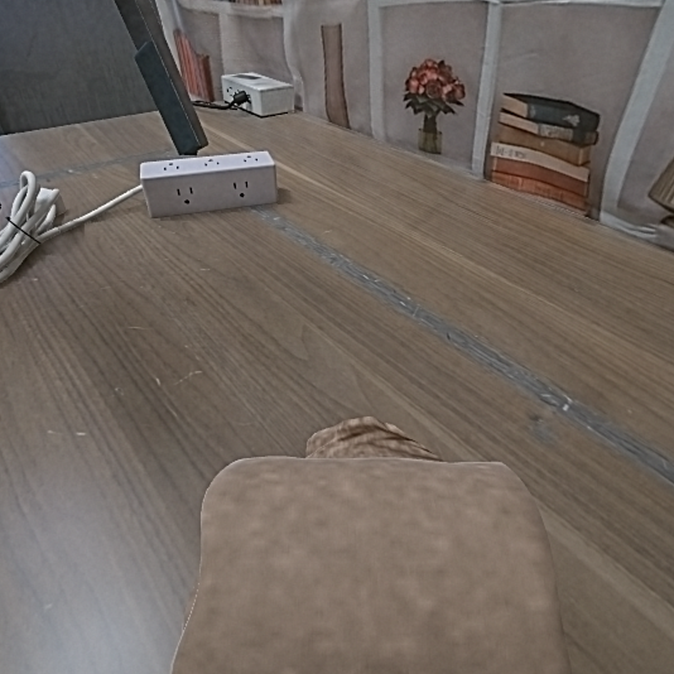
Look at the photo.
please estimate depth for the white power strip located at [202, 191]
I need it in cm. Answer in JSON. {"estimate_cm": 47.6}
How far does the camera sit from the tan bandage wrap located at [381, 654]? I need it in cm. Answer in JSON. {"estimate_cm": 8.7}
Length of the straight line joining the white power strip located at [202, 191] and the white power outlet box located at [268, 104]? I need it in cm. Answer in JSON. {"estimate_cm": 37.9}
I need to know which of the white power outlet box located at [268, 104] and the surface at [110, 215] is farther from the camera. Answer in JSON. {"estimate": "white power outlet box located at [268, 104]"}
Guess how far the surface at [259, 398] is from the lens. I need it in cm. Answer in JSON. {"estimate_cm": 29.6}
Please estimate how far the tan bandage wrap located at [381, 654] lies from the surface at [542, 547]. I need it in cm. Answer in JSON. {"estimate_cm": 3.8}
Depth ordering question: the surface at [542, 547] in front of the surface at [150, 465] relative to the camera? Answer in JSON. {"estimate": true}
